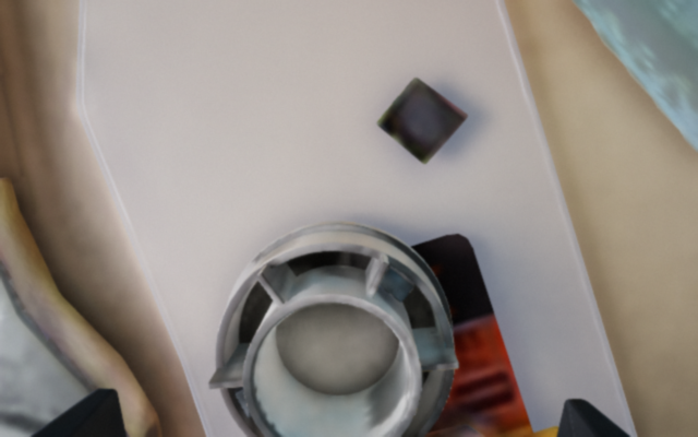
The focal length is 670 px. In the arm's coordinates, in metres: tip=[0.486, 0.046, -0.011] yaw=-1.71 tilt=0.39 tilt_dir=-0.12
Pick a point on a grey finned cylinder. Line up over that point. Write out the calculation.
Grey finned cylinder: at (369, 321)
Going straight down, the gripper lands at: (346, 344)
Offset right in the picture ≈ 0.004 m
Offset up in the picture ≈ 0.005 m
Picture right, in the arm's axes = (cos(yaw), sin(yaw)) = (cos(-1.71), sin(-1.71)) = (-0.139, -0.990)
Picture up, in the arm's axes = (-sin(yaw), cos(yaw)) = (0.990, -0.139)
Move = offset right × picture right + offset up × picture up = 0.004 × (-0.139, -0.990) + 0.005 × (0.990, -0.139) = (0.004, -0.005) m
Goal = tip + move = (0.486, 0.046) + (0.004, -0.005) = (0.490, 0.041) m
Length of the move = √(0.004² + (-0.005)²) = 0.006 m
Lined up to begin with (within 0.02 m)? 0.006 < 0.02, so yes
